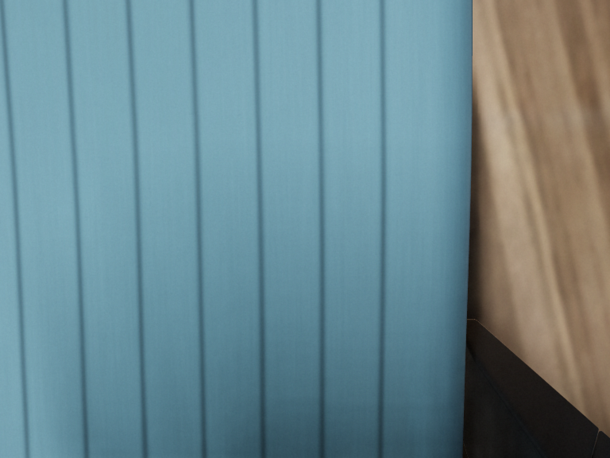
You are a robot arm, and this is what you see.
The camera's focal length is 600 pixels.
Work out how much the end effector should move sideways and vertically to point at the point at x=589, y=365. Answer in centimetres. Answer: 7.6 cm to the right and 1.3 cm down
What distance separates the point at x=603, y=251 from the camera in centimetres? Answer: roughly 12.8 cm
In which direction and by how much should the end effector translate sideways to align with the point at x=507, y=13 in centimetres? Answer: 5.5 cm to the right
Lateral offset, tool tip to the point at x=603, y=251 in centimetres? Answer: 7.7 cm to the right
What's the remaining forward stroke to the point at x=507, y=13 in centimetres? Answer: roughly 3.7 cm
